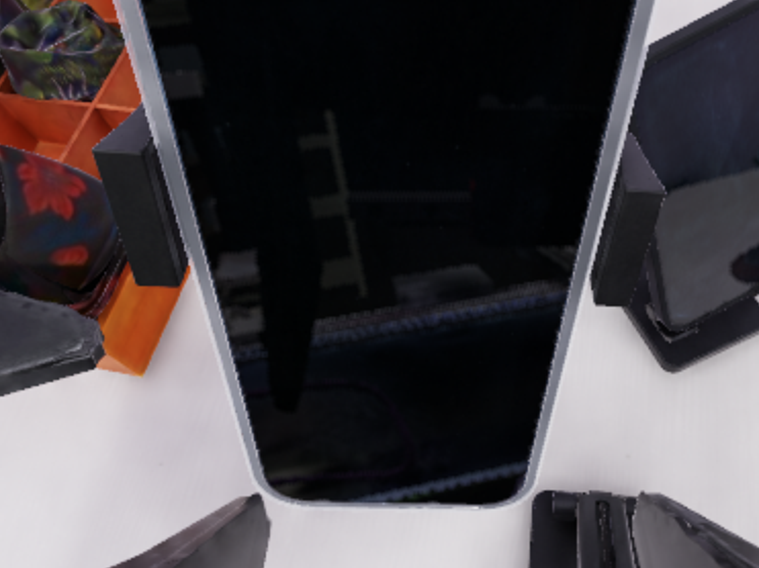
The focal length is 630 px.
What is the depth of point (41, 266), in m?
0.367
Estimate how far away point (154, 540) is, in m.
0.365
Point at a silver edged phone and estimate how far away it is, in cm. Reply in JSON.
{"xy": [318, 50], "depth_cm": 9.3}
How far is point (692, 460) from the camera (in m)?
0.355
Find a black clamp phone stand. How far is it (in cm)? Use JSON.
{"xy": [142, 164], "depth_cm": 9.9}
